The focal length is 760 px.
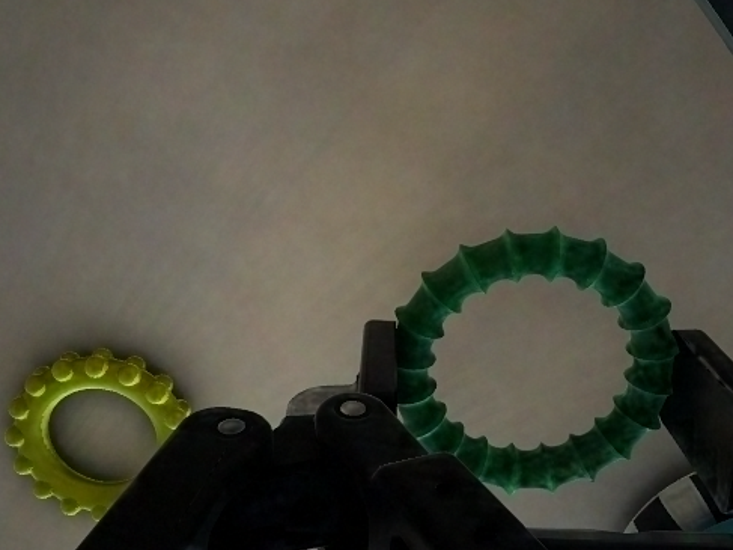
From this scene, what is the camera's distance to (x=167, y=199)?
259 millimetres

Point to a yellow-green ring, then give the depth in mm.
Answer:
(100, 495), 287 mm

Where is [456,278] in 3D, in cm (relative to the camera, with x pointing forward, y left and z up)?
(15.3, -1.8, -0.1)

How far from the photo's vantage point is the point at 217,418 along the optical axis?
0.382ft

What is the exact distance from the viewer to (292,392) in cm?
28.2

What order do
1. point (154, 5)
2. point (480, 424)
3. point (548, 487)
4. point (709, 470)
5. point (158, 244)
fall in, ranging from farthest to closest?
point (480, 424)
point (158, 244)
point (154, 5)
point (548, 487)
point (709, 470)

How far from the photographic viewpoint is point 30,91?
0.816 feet

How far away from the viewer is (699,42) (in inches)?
9.41

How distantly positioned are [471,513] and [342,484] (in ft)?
0.111

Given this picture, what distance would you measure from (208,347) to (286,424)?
0.156 metres

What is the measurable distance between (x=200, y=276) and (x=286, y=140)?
0.188 feet

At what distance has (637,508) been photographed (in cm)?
29.7

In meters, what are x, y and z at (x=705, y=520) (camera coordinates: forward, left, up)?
(0.268, -0.122, -0.088)

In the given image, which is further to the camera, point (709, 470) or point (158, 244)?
point (158, 244)

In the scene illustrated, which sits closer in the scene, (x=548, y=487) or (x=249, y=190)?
(x=548, y=487)

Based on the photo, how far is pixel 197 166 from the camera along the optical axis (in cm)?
25.6

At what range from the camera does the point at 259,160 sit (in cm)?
25.4

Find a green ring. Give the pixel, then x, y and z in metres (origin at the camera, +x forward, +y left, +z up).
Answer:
[632, 297], at (0.152, -0.054, -0.005)

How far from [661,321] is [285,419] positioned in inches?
3.14
